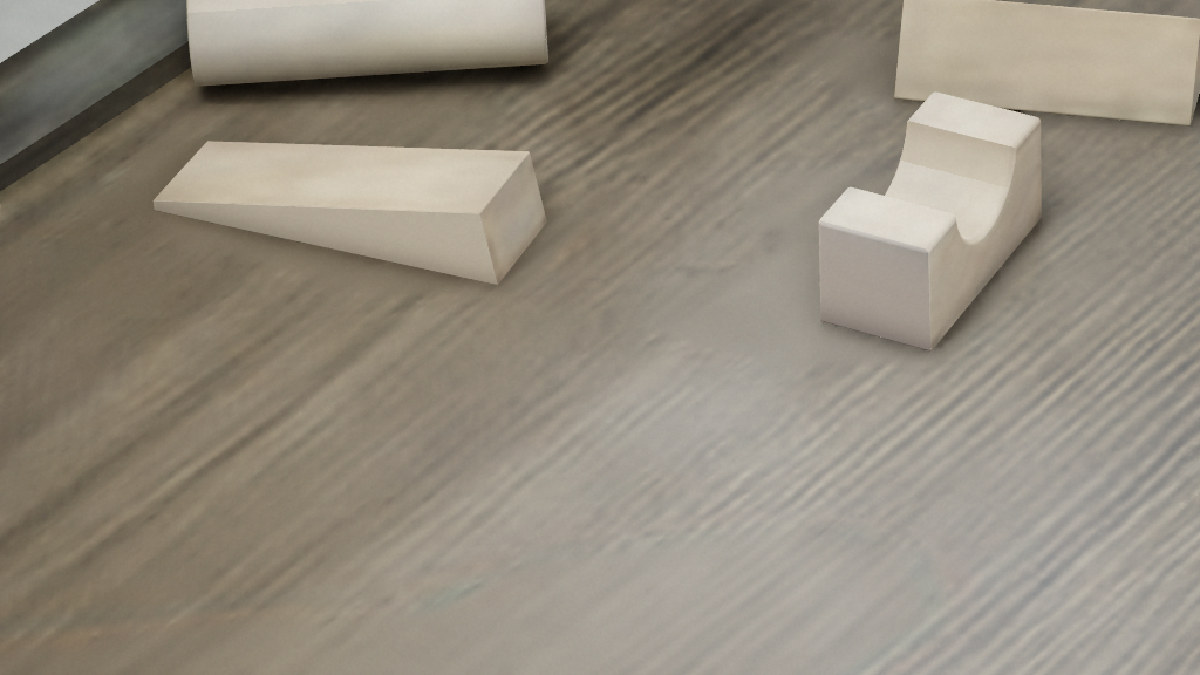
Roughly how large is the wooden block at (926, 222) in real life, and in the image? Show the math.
Physical span: about 6.9 cm
Opposite edges: (841, 326), (1018, 112)
Apparent span = sqrt((1018 - 841)^2 + (326 - 112)^2) = 278 px
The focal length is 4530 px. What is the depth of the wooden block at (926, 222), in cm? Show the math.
Depth = focal length * physical span / apparent span = 4530 * 6.9 / 278 = 112.4 cm
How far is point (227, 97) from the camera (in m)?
1.156
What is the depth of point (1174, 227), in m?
1.087
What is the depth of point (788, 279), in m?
1.078
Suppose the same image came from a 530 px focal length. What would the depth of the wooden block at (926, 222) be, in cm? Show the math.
Depth = focal length * physical span / apparent span = 530 * 6.9 / 278 = 13.2 cm
